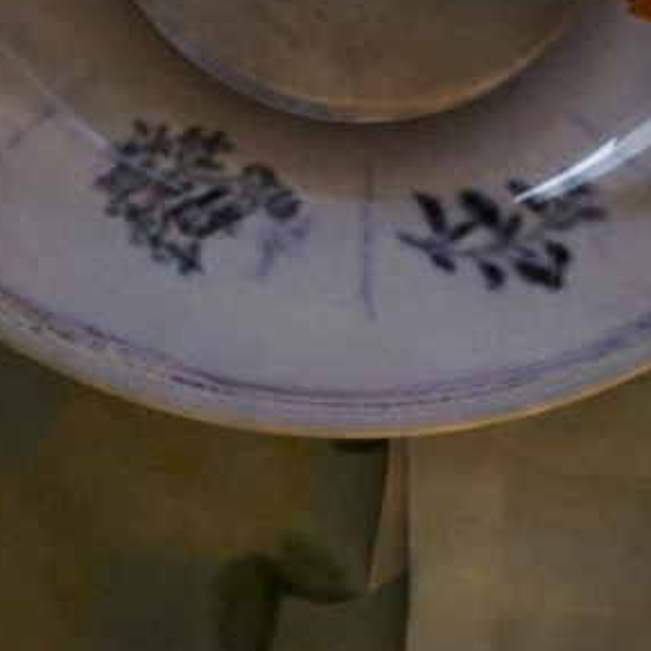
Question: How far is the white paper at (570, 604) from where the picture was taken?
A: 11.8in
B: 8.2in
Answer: A: 11.8in

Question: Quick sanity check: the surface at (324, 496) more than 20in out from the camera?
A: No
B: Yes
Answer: A: No

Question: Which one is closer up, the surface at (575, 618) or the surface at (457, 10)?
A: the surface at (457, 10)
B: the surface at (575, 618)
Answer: A: the surface at (457, 10)

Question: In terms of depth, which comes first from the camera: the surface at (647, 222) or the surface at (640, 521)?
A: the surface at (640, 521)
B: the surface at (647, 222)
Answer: B: the surface at (647, 222)

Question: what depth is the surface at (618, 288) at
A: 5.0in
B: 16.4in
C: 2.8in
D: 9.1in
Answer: D: 9.1in

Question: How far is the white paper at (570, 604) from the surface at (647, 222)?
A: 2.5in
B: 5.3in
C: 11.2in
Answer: B: 5.3in

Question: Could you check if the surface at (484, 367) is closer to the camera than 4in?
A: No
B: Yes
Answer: A: No

